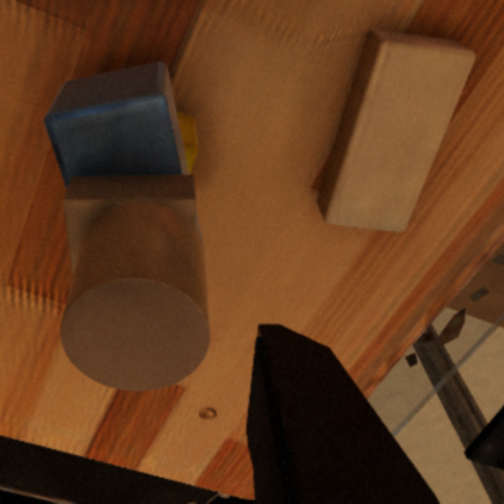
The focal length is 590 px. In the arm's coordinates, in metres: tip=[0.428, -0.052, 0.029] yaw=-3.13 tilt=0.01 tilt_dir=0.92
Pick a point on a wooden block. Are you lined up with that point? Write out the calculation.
Wooden block: at (91, 200)
Going straight down, the gripper lands at: (109, 328)
Gap right in the image ≈ -0.007 m
Gap up in the image ≈ 0.012 m
Image right, in the arm's axes = (cos(yaw), sin(yaw)) = (cos(-3.13), sin(-3.13)) = (-1.000, -0.012)
Image up, in the arm's axes = (-sin(yaw), cos(yaw)) = (0.012, -1.000)
Move = gap right × image right + gap up × image up = -0.007 × (-1.000, -0.012) + 0.012 × (0.012, -1.000) = (0.007, -0.012) m
Target = tip + move = (0.428, -0.052) + (0.007, -0.012) = (0.435, -0.064) m
Length of the move = √(0.007² + (-0.012)²) = 0.014 m
Lined up (within 0.02 m)? 0.014 < 0.02, so yes
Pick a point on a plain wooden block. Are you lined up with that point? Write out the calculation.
Plain wooden block: at (391, 156)
Going straight down, the gripper lands at: (109, 328)
Gap right in the image ≈ 0.081 m
Gap up in the image ≈ -0.003 m
Image right, in the arm's axes = (cos(yaw), sin(yaw)) = (cos(-3.13), sin(-3.13)) = (-1.000, -0.012)
Image up, in the arm's axes = (-sin(yaw), cos(yaw)) = (0.012, -1.000)
Move = gap right × image right + gap up × image up = 0.081 × (-1.000, -0.012) + (-0.003) × (0.012, -1.000) = (-0.081, 0.002) m
Target = tip + move = (0.428, -0.052) + (-0.081, 0.002) = (0.347, -0.050) m
Length of the move = √((-0.081)² + 0.002²) = 0.081 m
Lined up (within 0.02 m)? 0.081 ≥ 0.02, so no
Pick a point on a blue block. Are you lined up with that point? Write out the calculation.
Blue block: at (88, 132)
Going straight down, the gripper lands at: (109, 328)
Gap right in the image ≈ -0.008 m
Gap up in the image ≈ 0.022 m
Image right, in the arm's axes = (cos(yaw), sin(yaw)) = (cos(-3.13), sin(-3.13)) = (-1.000, -0.012)
Image up, in the arm's axes = (-sin(yaw), cos(yaw)) = (0.012, -1.000)
Move = gap right × image right + gap up × image up = -0.008 × (-1.000, -0.012) + 0.022 × (0.012, -1.000) = (0.008, -0.022) m
Target = tip + move = (0.428, -0.052) + (0.008, -0.022) = (0.436, -0.074) m
Length of the move = √(0.008² + (-0.022)²) = 0.023 m
Lined up (within 0.02 m)? 0.023 ≥ 0.02, so no
